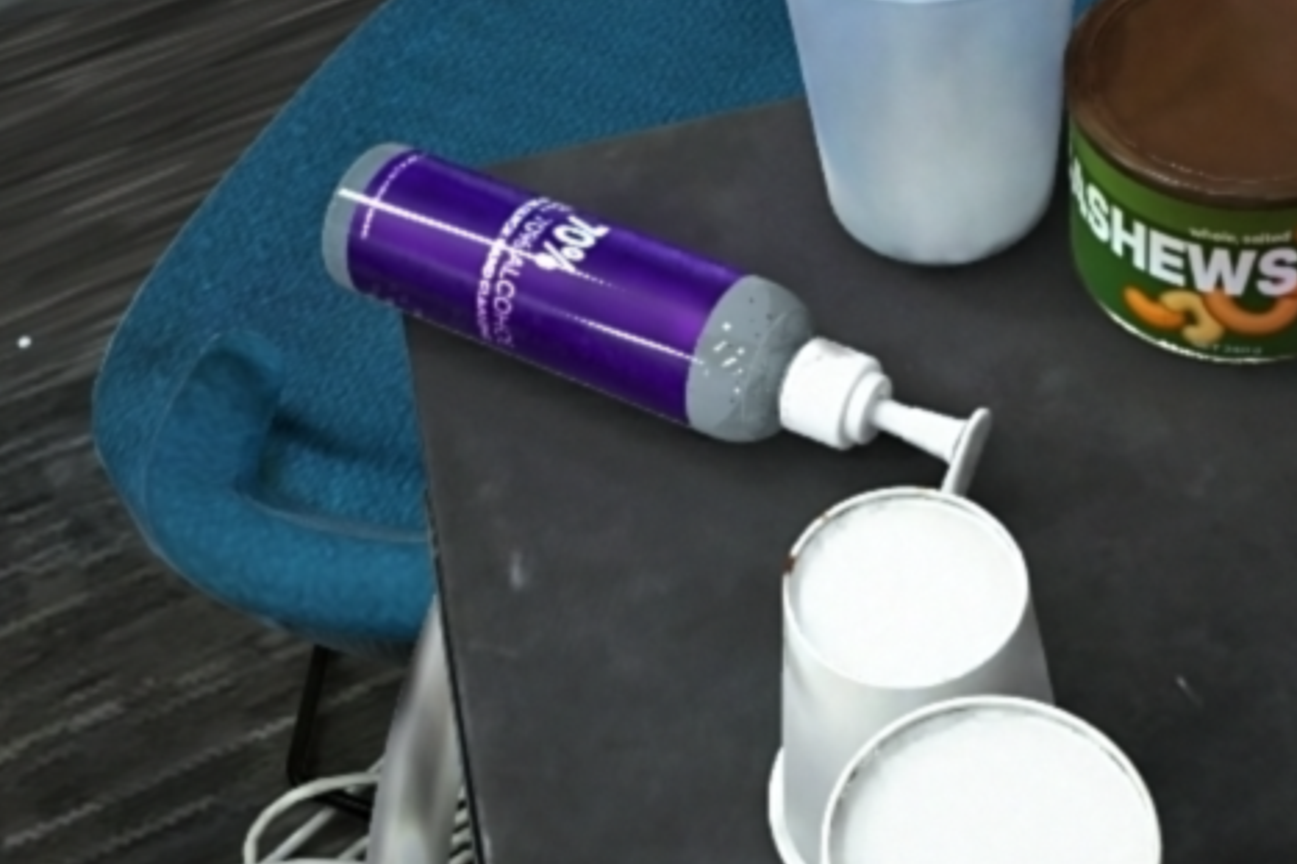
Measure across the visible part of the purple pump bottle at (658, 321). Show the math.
Real size ≈ 4.7 cm
Edges: (626, 402), (687, 250)
Apparent size = √((687 − 626)² + (402 − 250)²) = 164 px
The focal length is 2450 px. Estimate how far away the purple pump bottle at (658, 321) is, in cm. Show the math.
Depth = focal length × real size / apparent size = 2450 × 4.7 / 164 = 70.2 cm
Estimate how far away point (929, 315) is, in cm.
74.2
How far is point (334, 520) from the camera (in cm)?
123.8
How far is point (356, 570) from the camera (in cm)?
108.0
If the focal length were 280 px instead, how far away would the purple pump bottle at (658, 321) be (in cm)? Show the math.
Depth = focal length × real size / apparent size = 280 × 4.7 / 164 = 8.0 cm
